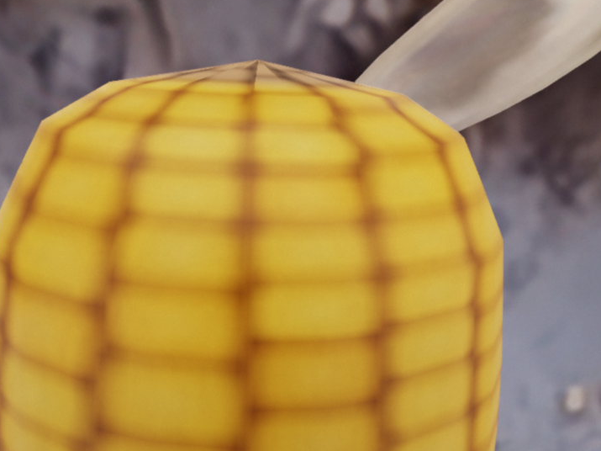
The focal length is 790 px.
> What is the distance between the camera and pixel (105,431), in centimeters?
~5.5 cm
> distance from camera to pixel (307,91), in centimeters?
~6.2 cm
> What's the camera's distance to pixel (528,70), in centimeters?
~22.9 cm
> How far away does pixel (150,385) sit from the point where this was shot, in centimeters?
~5.4 cm
